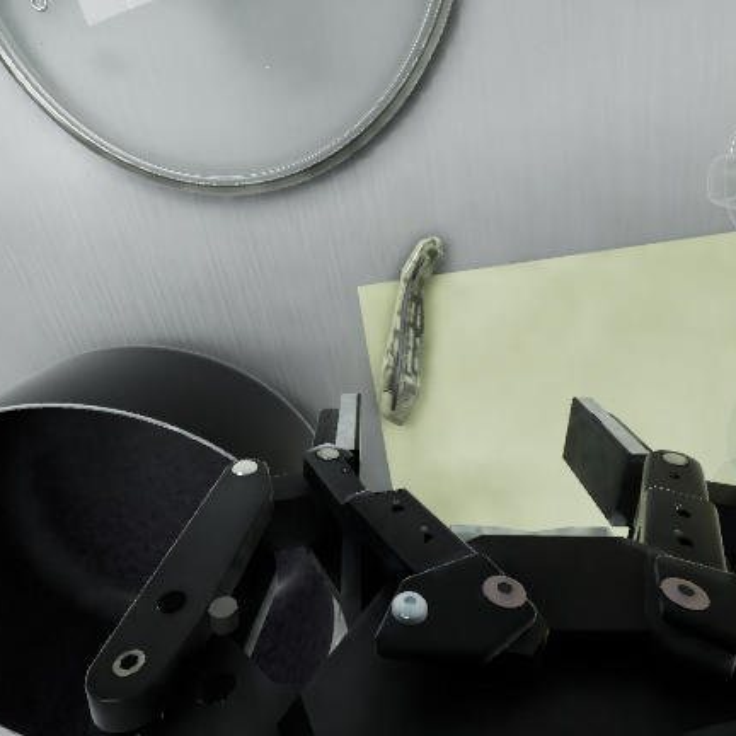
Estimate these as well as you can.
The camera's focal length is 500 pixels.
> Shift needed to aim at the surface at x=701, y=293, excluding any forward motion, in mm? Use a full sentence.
To face the surface at x=701, y=293 head-on, the hand should translate 168 mm right and 12 mm up.
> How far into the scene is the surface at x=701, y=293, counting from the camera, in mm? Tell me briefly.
The surface at x=701, y=293 is at a depth of 299 mm.
